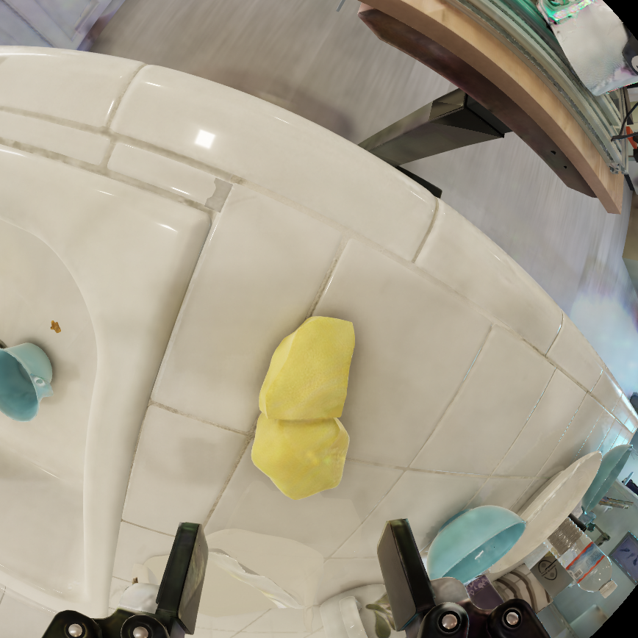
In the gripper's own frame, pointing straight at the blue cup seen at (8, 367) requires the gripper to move down.
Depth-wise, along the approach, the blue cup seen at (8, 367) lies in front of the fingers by 19.5cm.
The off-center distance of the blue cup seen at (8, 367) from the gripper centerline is 36.2cm to the left.
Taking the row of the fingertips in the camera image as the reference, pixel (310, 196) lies above it.
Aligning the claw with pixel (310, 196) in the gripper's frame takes 0.9cm to the right and 11.6cm up.
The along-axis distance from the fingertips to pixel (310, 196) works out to 6.4cm.
